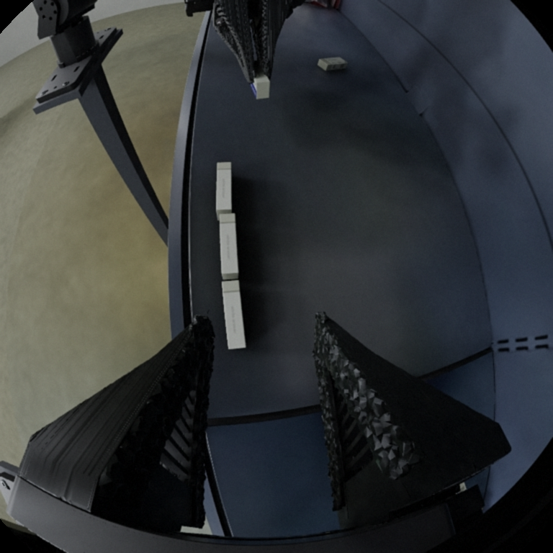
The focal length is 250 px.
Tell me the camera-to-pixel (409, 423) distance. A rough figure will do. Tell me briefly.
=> Maybe 4 cm.
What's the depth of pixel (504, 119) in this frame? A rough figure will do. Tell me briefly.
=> About 15 cm from the camera.
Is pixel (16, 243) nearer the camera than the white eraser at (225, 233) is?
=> nope
